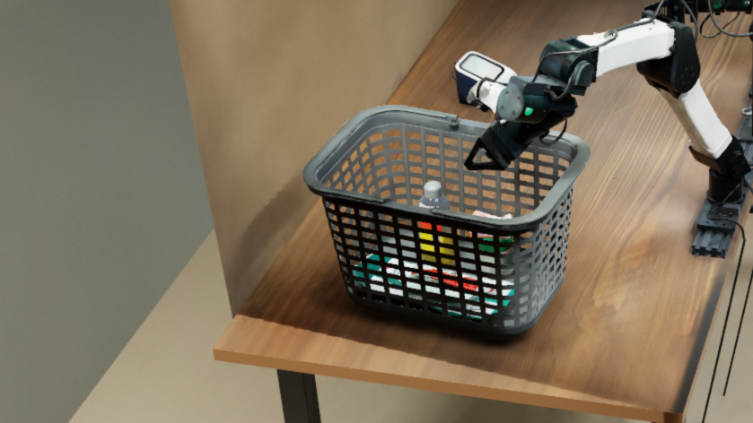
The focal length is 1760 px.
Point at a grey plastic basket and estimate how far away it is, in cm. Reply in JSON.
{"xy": [541, 289], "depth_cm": 294.0}
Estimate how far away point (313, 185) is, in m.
2.895
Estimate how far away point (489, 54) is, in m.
3.843
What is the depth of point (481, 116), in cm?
361.6
